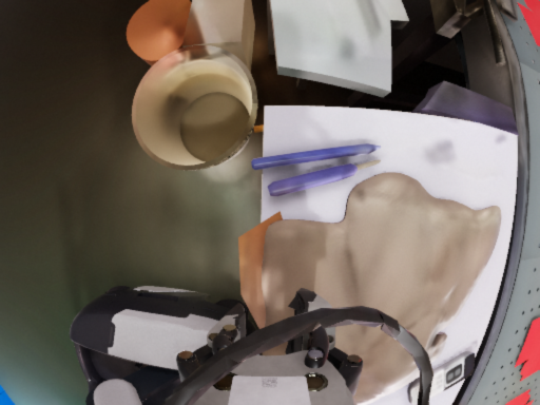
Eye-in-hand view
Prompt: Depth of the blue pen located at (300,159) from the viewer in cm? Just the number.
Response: 19.8

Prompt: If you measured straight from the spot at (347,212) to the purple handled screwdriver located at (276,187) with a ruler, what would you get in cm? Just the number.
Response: 6.1

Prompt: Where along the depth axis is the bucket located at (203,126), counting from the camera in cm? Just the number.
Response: 95.2

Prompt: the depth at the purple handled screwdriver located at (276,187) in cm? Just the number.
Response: 20.0

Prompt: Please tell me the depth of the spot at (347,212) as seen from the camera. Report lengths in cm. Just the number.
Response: 20.9

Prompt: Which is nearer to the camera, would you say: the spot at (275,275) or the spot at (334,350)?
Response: spot at (334,350)

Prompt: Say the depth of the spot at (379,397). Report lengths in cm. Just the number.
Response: 22.6

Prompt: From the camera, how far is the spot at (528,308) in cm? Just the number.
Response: 22.2

